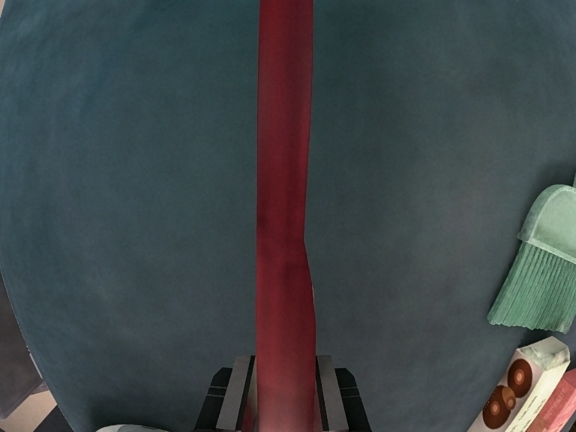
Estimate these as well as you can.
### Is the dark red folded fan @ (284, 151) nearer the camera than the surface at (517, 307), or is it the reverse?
Of the dark red folded fan @ (284, 151) and the surface at (517, 307), the lower depth value goes to the dark red folded fan @ (284, 151).

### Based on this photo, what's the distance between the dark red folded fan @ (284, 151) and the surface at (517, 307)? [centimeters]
In the real scene, the dark red folded fan @ (284, 151) and the surface at (517, 307) are separated by 20cm, point to point.

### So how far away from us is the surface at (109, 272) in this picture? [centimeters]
Measured from the camera, the surface at (109, 272) is 16cm away.

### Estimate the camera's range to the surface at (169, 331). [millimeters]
The estimated depth of the surface at (169, 331) from the camera is 163mm.

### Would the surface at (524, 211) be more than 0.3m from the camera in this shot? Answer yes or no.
No.

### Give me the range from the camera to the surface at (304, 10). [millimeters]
The surface at (304, 10) has a depth from the camera of 60mm.

